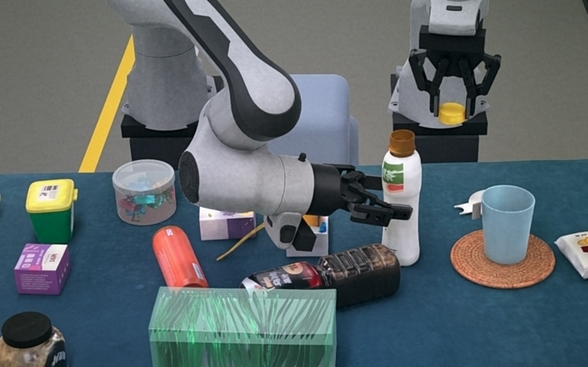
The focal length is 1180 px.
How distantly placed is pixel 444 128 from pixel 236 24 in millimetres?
667

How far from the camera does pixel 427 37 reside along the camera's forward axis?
1.63 m

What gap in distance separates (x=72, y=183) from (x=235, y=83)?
0.46m

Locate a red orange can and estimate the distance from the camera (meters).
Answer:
(175, 268), 1.726 meters

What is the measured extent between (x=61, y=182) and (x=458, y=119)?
0.64m

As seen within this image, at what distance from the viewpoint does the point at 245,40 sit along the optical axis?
1.58m

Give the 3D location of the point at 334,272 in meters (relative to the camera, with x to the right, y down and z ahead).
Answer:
(0.057, 0.127, 1.679)

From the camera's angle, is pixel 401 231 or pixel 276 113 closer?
pixel 276 113

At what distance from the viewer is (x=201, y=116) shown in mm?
1651

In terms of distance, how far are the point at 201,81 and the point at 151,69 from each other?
0.10m

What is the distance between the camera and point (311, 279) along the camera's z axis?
1669 mm

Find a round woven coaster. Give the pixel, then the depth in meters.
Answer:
(538,250), 1.807 meters

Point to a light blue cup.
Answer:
(498, 219)

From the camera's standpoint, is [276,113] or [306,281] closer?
[276,113]

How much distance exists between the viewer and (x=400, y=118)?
2153 millimetres

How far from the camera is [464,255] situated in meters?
1.81

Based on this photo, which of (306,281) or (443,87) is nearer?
(306,281)

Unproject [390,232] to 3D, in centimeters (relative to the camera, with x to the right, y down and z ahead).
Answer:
(14.5, 7.4, 177.3)

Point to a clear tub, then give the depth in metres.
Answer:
(140, 210), 1.903 metres

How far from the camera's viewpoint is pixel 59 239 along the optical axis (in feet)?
6.15

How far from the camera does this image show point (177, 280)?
1704mm
